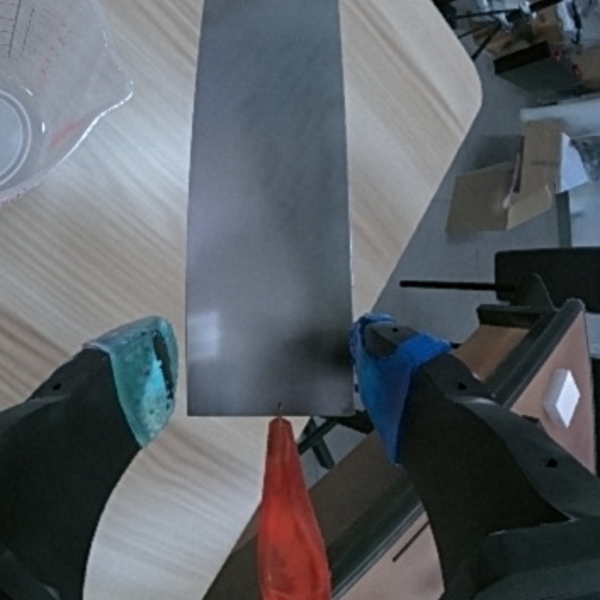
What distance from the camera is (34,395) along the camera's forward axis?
79mm

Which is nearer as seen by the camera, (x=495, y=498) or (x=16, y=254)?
(x=495, y=498)

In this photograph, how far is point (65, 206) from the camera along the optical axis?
21.1 cm

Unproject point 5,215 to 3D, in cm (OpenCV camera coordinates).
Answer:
(-13.7, -4.3, 19.4)

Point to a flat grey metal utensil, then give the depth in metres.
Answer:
[289, 75], 0.131 metres

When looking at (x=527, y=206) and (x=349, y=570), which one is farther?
(x=527, y=206)

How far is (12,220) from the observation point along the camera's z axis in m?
0.20

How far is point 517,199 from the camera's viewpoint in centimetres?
137.4

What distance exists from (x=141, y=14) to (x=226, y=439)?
24.8cm

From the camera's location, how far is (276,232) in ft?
0.41

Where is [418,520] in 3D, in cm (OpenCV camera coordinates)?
(9.6, 17.6, 34.8)

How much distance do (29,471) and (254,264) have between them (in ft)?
0.25

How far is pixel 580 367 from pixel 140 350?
22.85 inches

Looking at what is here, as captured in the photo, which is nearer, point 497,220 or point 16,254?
point 16,254

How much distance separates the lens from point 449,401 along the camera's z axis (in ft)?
0.25

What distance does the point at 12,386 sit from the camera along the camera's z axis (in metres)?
0.20

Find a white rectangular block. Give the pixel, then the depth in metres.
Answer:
(554,398), 0.454 metres

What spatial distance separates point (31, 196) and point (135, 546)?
0.638 ft

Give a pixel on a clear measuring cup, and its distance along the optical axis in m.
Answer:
[21, 39], 0.161 m

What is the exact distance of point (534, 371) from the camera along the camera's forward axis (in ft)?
1.46
